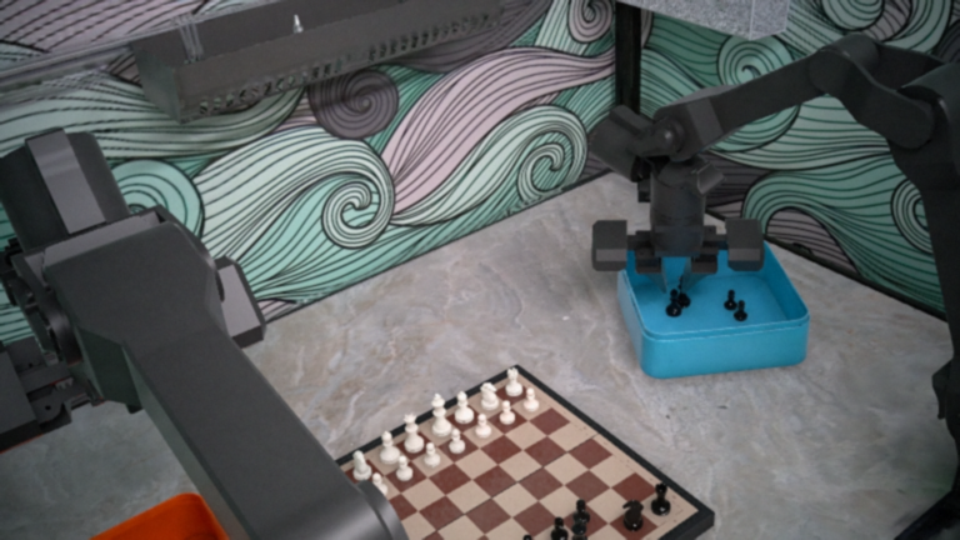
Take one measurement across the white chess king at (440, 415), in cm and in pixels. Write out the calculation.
Physical size ≈ 4.3 cm
Endpoints: (440, 396), (442, 436)
Size in the image = √((442 - 440)² + (436 - 396)²) = 40 px
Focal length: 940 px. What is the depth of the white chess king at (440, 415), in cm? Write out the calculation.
Depth = focal length · physical size / size in the image = 940 · 4.3 / 40 = 101.0 cm
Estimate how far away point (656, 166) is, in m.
0.965
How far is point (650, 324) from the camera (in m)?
1.119
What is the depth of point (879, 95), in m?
0.716
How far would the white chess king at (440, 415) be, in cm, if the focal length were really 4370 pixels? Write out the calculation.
Depth = focal length · physical size / size in the image = 4370 · 4.3 / 40 = 469.8 cm
